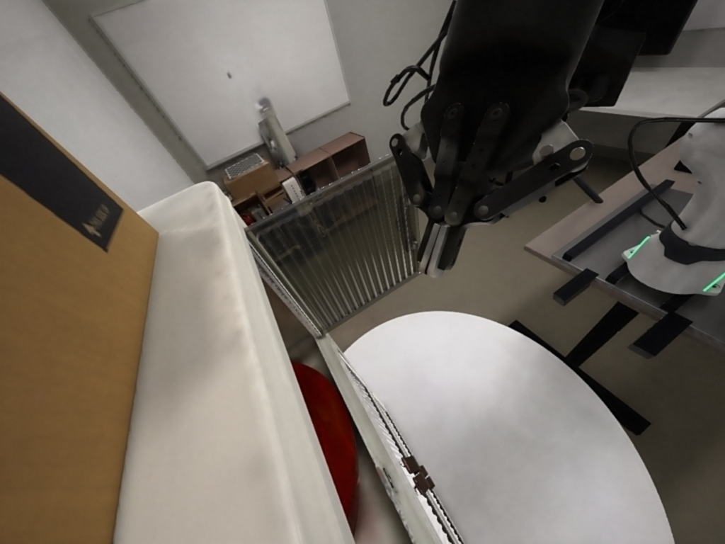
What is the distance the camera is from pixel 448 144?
0.503 feet

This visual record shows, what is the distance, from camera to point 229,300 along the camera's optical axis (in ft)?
0.338

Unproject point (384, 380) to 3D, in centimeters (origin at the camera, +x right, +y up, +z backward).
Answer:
(8.0, -38.9, -85.7)

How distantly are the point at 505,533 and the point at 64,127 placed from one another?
165.8 centimetres

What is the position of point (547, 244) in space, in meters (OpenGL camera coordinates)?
(0.648, 0.095, -0.837)

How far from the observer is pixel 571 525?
0.549 metres

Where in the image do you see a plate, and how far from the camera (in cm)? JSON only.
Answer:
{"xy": [352, 518], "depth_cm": 24.2}

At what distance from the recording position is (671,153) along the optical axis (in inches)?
37.92

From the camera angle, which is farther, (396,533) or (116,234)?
(396,533)

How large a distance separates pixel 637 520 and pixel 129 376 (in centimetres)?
97.2

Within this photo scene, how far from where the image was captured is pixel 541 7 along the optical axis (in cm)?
10.9

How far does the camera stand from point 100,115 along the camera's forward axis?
102.6 cm

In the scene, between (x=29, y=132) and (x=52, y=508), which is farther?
(x=29, y=132)

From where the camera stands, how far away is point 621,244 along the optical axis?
2.474 feet

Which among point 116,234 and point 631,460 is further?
point 631,460

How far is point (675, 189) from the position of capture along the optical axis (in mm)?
848

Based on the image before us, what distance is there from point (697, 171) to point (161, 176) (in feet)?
6.378

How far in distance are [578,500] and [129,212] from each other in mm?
974
